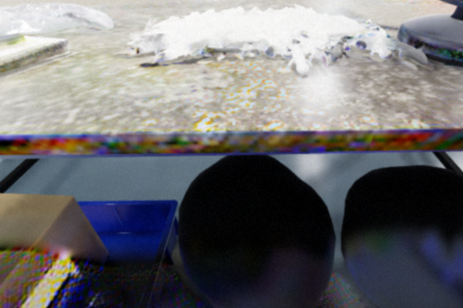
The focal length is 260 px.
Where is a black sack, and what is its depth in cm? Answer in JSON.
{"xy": [232, 235], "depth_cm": 57.2}
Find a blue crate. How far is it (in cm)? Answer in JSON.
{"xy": [136, 261], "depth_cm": 85.7}
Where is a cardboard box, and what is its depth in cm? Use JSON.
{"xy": [0, 269], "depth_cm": 55.3}
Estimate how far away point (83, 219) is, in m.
0.76
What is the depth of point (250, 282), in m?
0.56
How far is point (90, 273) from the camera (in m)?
0.79
